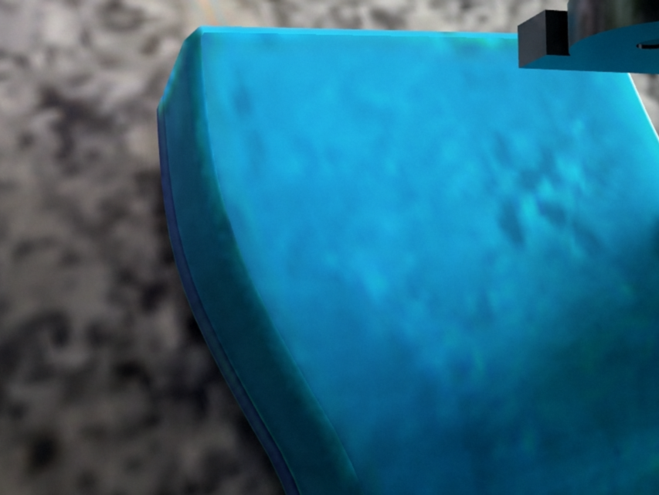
What distance is the surface at column 567, row 372 from the camera at? Use cm.
Answer: 11.0
distance camera the surface at column 402, row 169
Use cm.
Answer: 11.1
In this picture, how far from the camera is the surface at column 622, row 457? Use cm.
Answer: 10.9
